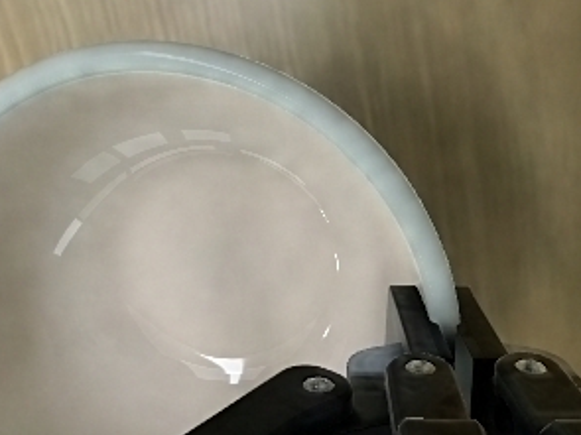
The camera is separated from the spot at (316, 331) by 20.9cm.
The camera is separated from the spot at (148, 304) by 21.8cm.
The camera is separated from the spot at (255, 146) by 19.4cm.
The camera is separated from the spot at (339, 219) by 19.5cm.
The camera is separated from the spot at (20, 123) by 16.4cm.
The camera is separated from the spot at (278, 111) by 17.2cm.
